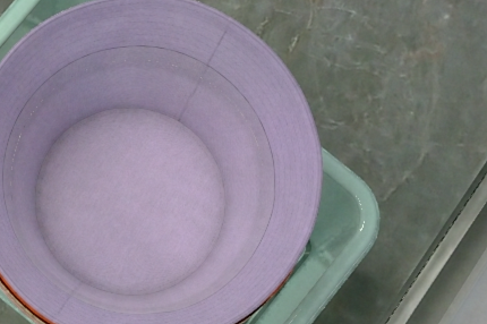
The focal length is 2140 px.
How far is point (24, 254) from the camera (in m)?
1.39
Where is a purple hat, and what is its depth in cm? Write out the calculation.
Pixel: (136, 195)
Opposite edges: (16, 43), (269, 296)
Span in the image = sqrt((269 - 16)^2 + (296 - 43)^2) = 358 px
Real span ≈ 23.1 cm
Distance from the camera = focal length * real span / span in the image = 2140 * 23.1 / 358 = 138.1 cm
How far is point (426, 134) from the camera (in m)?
1.64
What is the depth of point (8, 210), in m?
1.40
